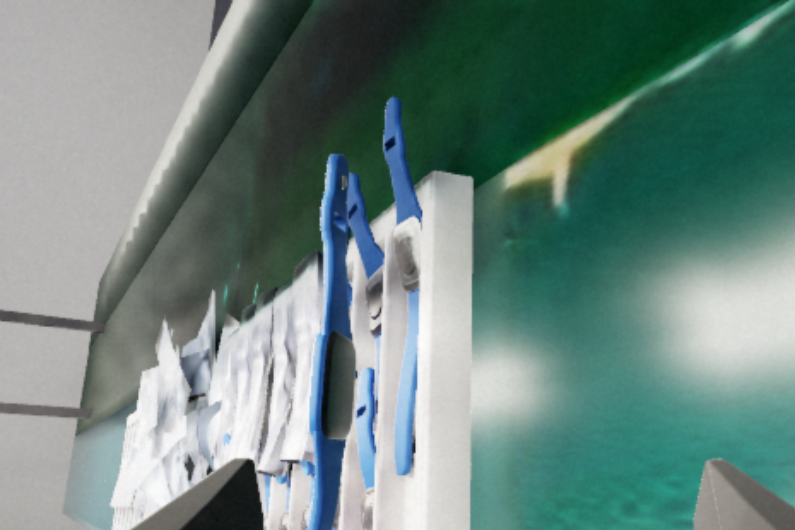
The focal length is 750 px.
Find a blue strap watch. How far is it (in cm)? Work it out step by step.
Position in the image: (406, 252)
Edges: (399, 99), (412, 440)
Span in the image = √((412 - 399)² + (440 - 99)²) = 341 px
Physical span ≈ 22.7 cm
Depth = focal length · physical span / span in the image = 750 · 22.7 / 341 = 49.9 cm
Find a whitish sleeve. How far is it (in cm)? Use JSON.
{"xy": [259, 404], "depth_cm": 69.1}
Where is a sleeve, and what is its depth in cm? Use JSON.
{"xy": [176, 426], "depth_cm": 97.9}
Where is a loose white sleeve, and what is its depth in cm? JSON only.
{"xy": [214, 407], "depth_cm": 87.0}
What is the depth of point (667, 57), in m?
0.354
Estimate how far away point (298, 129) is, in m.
0.905
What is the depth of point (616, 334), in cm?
35.2
